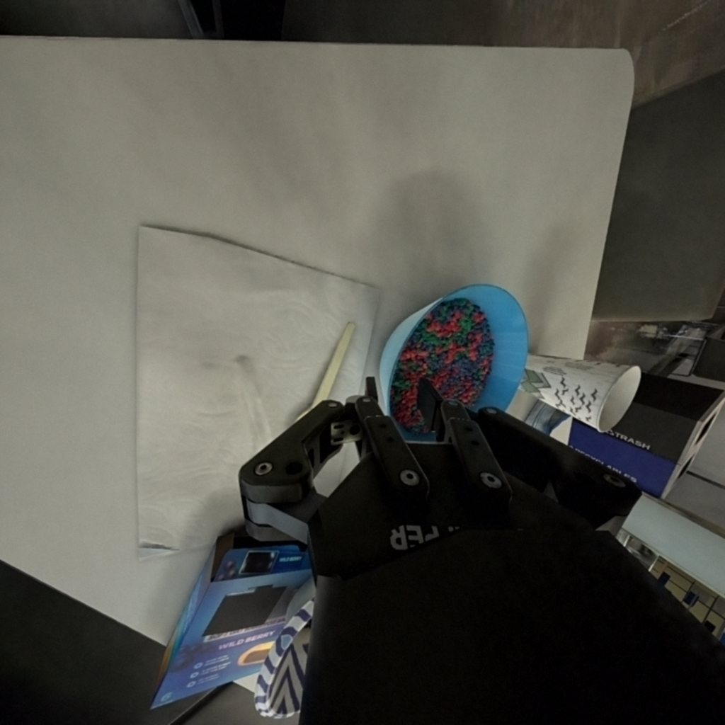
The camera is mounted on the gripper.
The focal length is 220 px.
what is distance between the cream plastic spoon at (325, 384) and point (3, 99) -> Approximately 22.9 centimetres.
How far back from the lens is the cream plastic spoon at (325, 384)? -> Depth: 21.3 centimetres.
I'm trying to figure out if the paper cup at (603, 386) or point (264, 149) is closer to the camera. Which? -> Point (264, 149) is in front.
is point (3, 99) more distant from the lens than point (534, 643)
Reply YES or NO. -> YES.
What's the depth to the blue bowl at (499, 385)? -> 26.1 centimetres.
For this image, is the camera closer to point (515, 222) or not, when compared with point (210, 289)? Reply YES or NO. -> NO.
